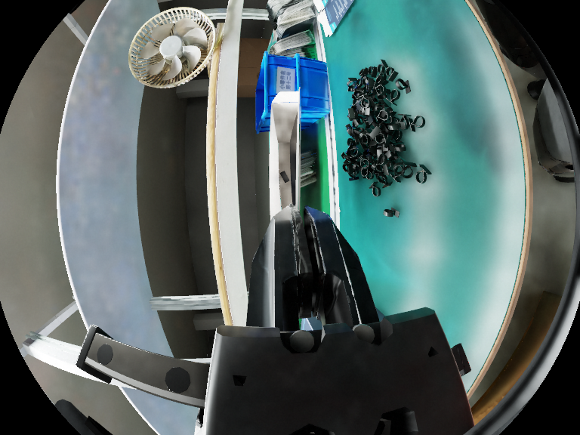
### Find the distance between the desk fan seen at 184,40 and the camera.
About 29.9 cm.

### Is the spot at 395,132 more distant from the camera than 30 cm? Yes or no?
No.

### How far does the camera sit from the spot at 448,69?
About 11.3 cm.

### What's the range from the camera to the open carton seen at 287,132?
About 19.3 cm.

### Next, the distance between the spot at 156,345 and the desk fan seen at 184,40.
About 93.4 cm.

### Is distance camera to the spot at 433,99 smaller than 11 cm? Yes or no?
No.

